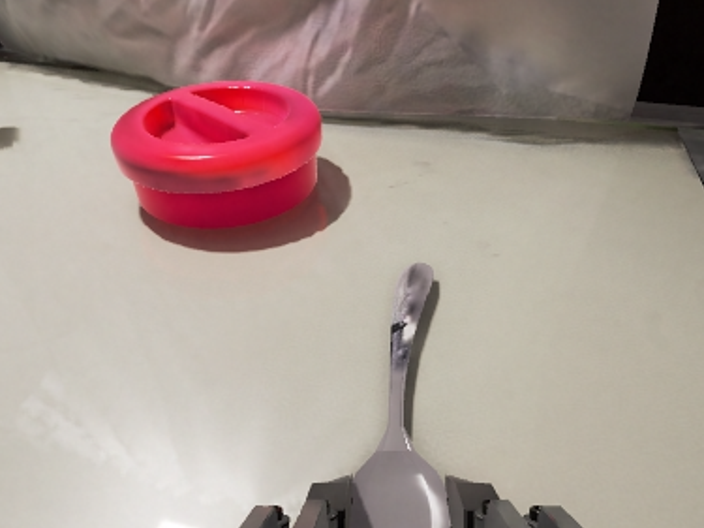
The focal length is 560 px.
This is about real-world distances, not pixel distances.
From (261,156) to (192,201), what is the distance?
0.053 meters

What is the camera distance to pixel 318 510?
0.142 meters

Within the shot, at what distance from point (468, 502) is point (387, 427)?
0.241 ft

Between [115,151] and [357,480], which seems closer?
[357,480]

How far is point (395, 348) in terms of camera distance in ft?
0.899

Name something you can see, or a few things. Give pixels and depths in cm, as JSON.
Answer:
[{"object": "metal spoon", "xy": [393, 500], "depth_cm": 21.7}]

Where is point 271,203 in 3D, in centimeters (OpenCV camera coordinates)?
(-5.2, -3.9, 36.9)

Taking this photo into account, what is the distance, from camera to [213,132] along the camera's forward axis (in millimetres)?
382

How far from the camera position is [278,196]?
0.369 m

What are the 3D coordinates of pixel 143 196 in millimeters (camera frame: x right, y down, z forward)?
(-134, -44, 374)

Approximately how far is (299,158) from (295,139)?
12 millimetres

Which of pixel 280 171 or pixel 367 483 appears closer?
pixel 367 483

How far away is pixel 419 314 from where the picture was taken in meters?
0.292

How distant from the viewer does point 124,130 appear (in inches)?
14.39

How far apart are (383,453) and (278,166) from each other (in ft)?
0.631

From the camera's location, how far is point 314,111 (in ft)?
1.268

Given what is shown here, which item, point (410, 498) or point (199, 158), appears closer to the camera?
point (410, 498)

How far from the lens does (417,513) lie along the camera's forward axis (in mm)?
212
